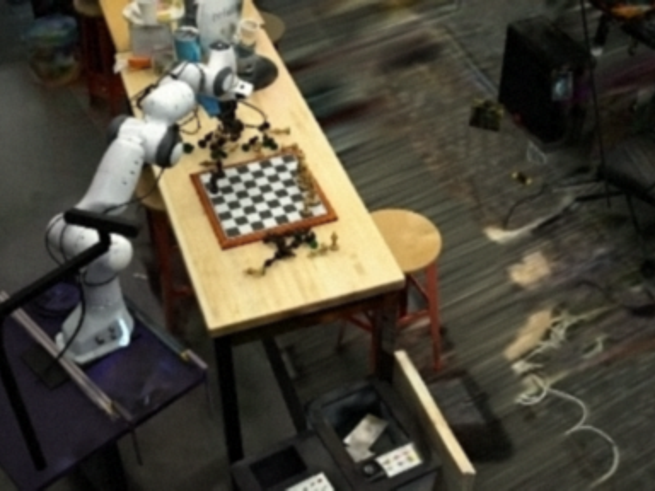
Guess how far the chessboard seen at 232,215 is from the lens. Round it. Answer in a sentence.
The z-distance from the camera to the chessboard seen at 232,215 is 3.0 m.
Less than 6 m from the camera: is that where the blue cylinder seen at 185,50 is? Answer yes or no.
Yes.
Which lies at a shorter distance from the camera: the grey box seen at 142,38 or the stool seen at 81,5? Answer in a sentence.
Checking the grey box seen at 142,38 against the stool seen at 81,5, the one with less depth is the grey box.
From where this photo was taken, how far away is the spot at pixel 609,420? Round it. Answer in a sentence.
From where the picture was taken, the spot at pixel 609,420 is about 3.6 m away.
